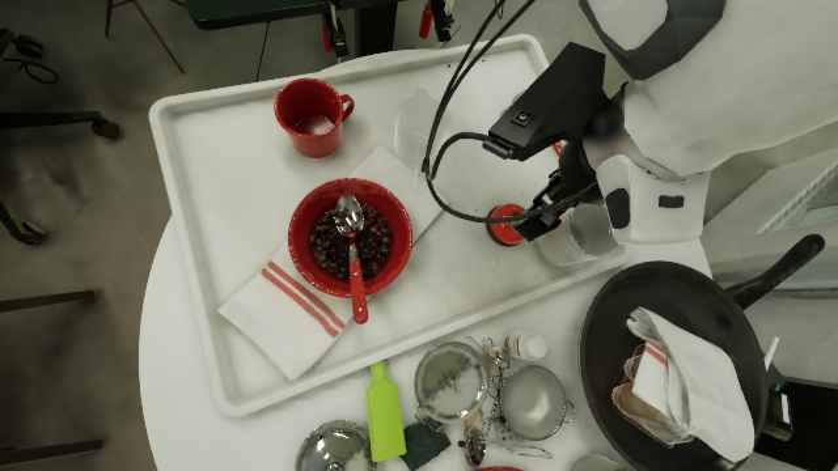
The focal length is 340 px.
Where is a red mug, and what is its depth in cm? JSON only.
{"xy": [320, 121], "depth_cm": 54.4}
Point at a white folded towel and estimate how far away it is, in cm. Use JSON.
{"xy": [671, 376], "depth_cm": 45.3}
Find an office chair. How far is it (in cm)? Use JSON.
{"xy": [47, 118], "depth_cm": 104.6}
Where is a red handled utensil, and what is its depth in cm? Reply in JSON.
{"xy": [355, 266], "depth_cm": 44.7}
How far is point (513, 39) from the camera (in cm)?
61.9
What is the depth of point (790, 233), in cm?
104.2
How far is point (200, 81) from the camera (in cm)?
128.0
